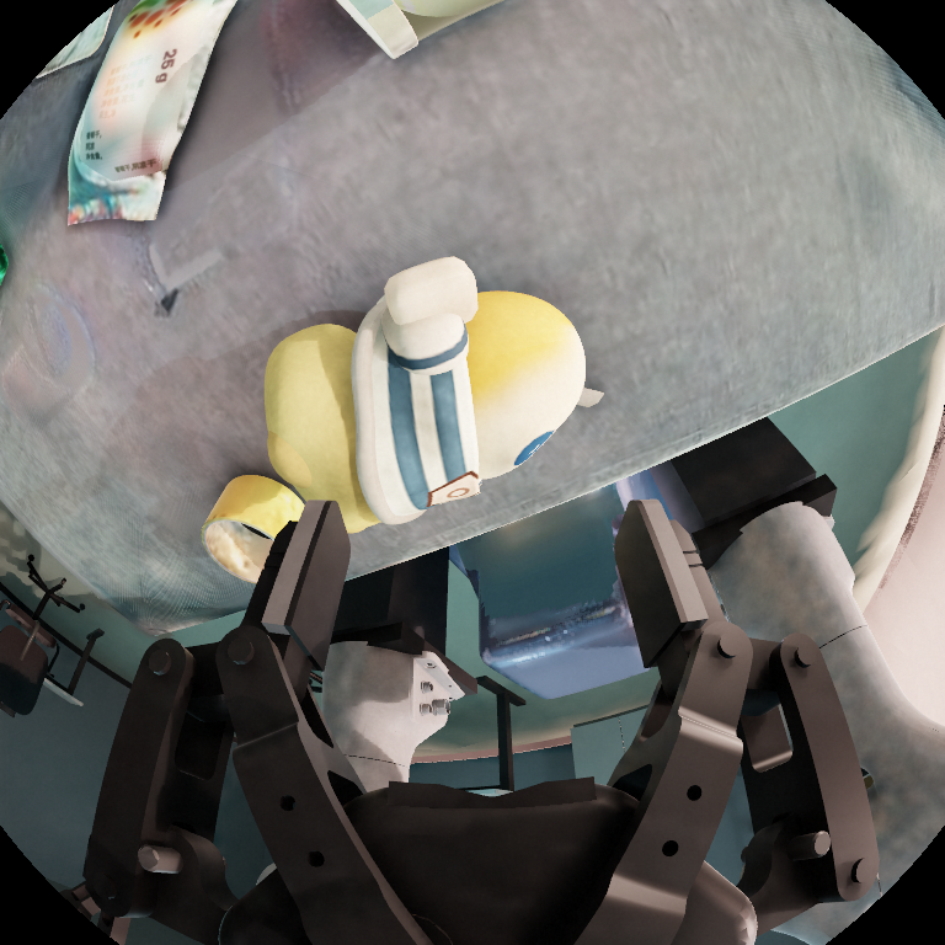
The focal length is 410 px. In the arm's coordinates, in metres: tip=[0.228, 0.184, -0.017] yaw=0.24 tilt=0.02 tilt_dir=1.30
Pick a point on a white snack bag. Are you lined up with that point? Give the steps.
White snack bag: pixel (122, 179)
Going straight down, the gripper lands at: (478, 386)
Error right in the image ≈ -0.218 m
Error up in the image ≈ 0.132 m
Image right, in the arm's axes = (cos(yaw), sin(yaw)) = (cos(0.24), sin(0.24)) = (0.971, 0.238)
Image up, in the arm's axes = (-sin(yaw), cos(yaw)) = (-0.238, 0.971)
Move = error right · image right + error up · image up = -0.218 · (0.971, 0.238) + 0.132 · (-0.238, 0.971) = (-0.243, 0.076) m
Target = tip + move = (0.228, 0.184) + (-0.243, 0.076) = (-0.015, 0.260) m
Length of the move = √((-0.243)² + 0.076²) = 0.255 m
Lined up (within 0.02 m)? 0.255 ≥ 0.02, so no
